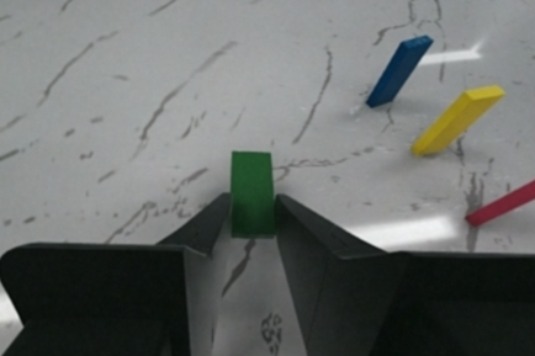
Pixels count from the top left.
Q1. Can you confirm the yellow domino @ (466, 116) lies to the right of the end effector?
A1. yep

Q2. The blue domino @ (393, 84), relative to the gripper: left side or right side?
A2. right

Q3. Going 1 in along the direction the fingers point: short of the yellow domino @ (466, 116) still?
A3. yep

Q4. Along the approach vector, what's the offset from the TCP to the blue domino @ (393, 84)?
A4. ~0.08 m

